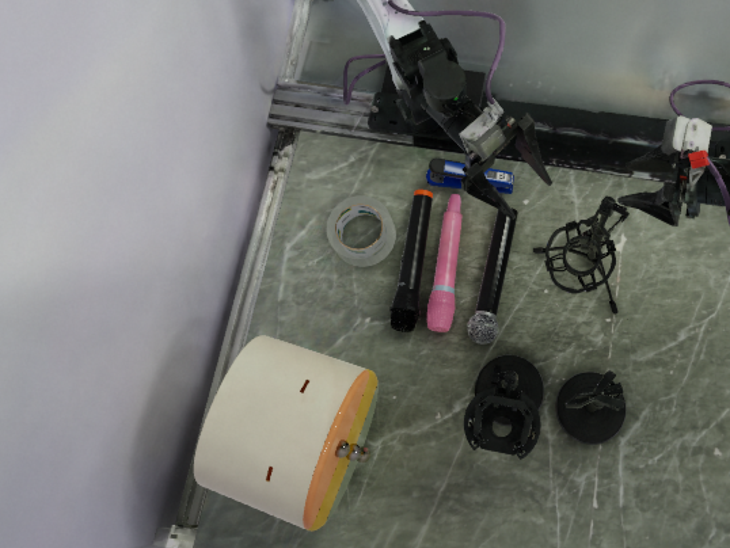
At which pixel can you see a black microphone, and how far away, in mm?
[478,326], 1378 mm

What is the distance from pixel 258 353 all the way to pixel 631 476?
0.602m

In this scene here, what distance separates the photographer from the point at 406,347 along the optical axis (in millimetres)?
1441

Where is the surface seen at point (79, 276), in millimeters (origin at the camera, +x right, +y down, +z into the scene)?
(-333, -4, 1080)

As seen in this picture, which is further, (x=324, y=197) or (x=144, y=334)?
(x=324, y=197)

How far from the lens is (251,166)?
1545 mm

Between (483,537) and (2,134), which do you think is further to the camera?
(483,537)

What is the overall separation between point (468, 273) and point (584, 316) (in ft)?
0.675

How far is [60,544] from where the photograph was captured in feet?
3.823

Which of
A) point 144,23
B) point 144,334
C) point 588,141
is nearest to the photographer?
point 144,23

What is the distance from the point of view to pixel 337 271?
1.492m

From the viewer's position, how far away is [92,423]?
3.884 ft

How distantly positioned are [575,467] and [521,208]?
0.432 meters

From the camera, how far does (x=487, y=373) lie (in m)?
1.391

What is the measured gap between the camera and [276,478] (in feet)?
3.888

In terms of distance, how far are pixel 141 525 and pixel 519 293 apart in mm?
676

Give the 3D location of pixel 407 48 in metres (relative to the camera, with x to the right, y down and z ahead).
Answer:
(0.061, -0.321, 1.186)

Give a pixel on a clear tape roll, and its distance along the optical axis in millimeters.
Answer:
[387, 225], 1440 millimeters

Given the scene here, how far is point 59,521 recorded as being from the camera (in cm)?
115.0
